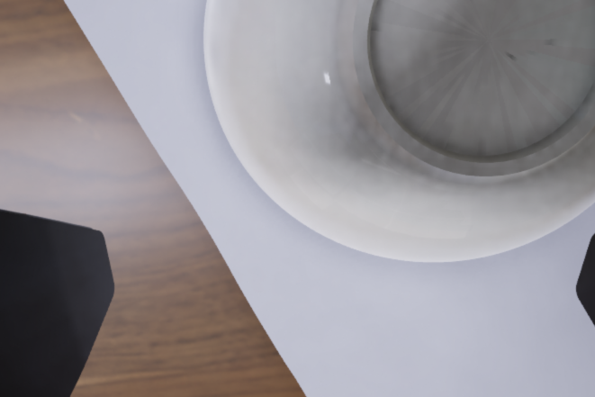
In your own frame, how far and which ways do you need to move to touch the white bowl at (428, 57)?

It's 2.0 centimeters right, 1.3 centimeters up and 4.9 centimeters forward.

In your own frame, how far and which ways do you need to move to touch the surface at (485, 307)?

It's 5.6 centimeters right, 8.7 centimeters down and 7.6 centimeters forward.

How far is the surface at (333, 364) displaced vertically from the end effector's aim, in the end effector frame?

Move 10.8 centimeters down.

How far ahead of your fingertips is the surface at (333, 364), counting only the way the gripper faces?

7.0 centimeters in the pointing direction.

